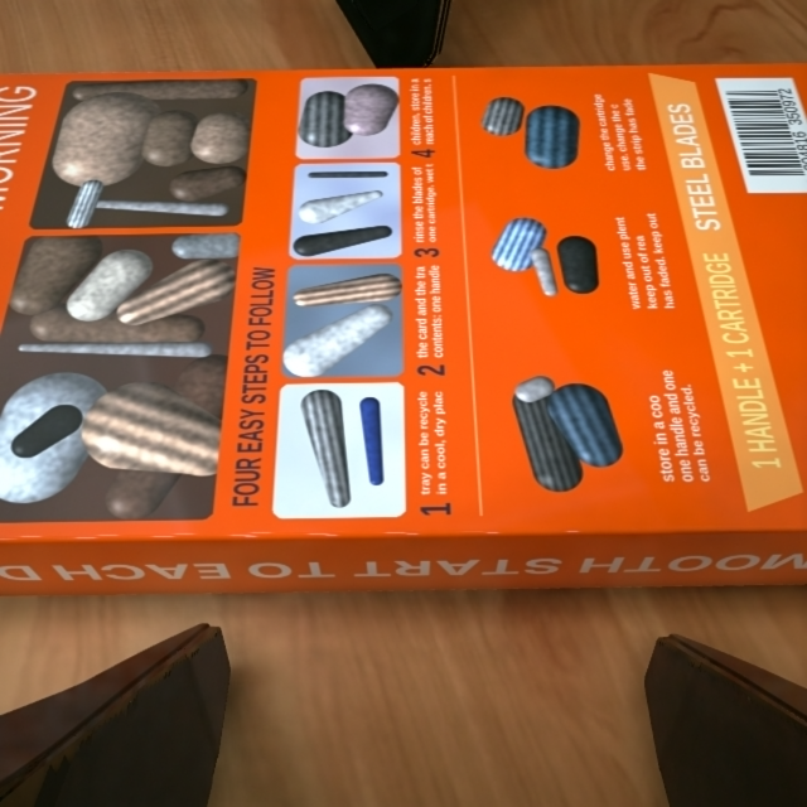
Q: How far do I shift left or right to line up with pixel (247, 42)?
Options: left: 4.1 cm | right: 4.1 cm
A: left: 4.1 cm
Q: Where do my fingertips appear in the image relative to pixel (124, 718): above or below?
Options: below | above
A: above
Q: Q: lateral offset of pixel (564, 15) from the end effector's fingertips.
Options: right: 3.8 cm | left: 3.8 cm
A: right: 3.8 cm
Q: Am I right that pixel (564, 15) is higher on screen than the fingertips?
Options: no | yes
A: yes
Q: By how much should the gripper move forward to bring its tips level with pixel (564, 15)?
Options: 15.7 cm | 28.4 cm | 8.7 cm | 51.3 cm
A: 15.7 cm
